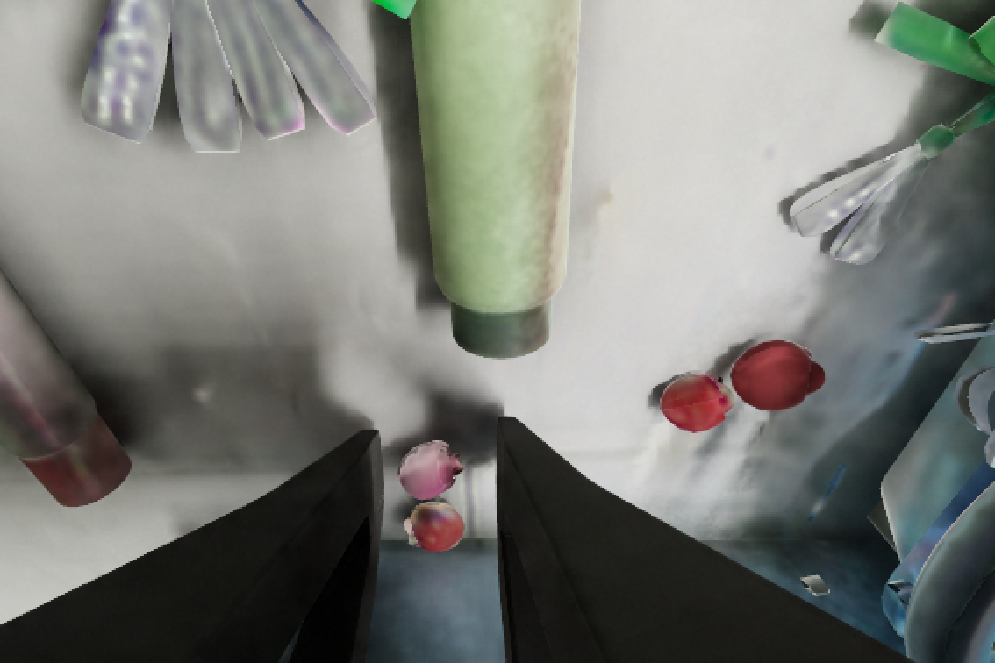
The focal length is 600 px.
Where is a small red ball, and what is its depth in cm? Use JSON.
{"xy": [429, 534], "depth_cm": 10.6}
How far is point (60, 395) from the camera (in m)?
0.08
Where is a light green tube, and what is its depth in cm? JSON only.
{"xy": [508, 128], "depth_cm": 5.8}
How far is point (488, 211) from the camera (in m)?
0.06
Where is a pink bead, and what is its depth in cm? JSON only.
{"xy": [434, 458], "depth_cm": 9.6}
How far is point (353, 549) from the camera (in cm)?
8.7
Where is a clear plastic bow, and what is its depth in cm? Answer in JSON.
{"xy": [883, 207], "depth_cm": 7.4}
